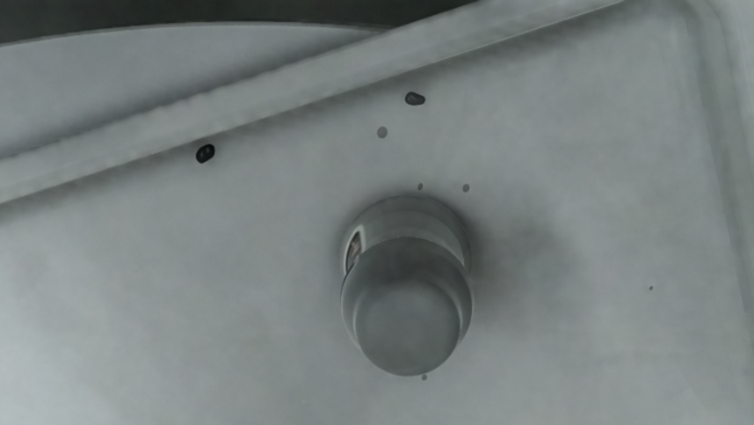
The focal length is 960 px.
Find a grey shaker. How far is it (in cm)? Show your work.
Location: (383, 267)
Edge pixels: (342, 287), (471, 284)
Span in the image = √((471 - 342)² + (287 - 284)²) = 129 px
Real span ≈ 3.7 cm
Depth = focal length · real span / span in the image = 960 · 3.7 / 129 = 27.5 cm
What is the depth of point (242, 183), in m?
0.313
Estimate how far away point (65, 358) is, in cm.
33.3
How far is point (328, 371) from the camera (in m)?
0.334
